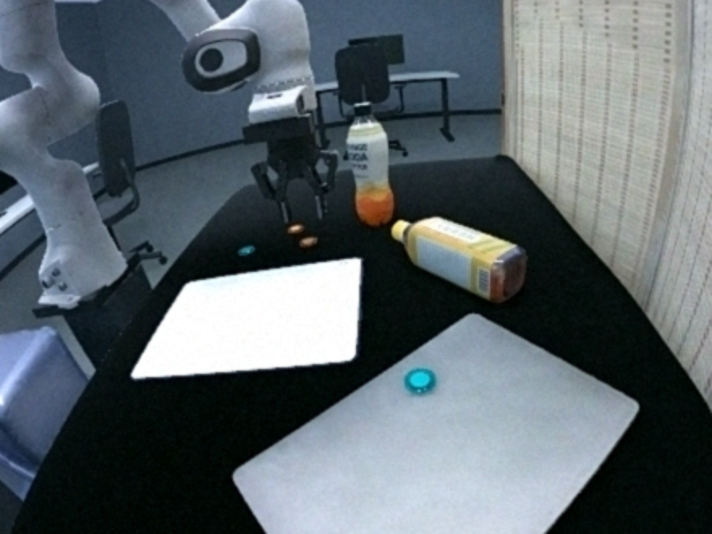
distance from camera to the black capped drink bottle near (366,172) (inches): 25.6
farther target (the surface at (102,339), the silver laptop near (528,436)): surface at (102,339)
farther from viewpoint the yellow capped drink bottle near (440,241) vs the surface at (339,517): yellow capped drink bottle near (440,241)
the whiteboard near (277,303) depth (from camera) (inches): 21.0
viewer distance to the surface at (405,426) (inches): 12.6
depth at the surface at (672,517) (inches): 7.7
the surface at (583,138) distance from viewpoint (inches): 29.2
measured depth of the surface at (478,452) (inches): 11.1
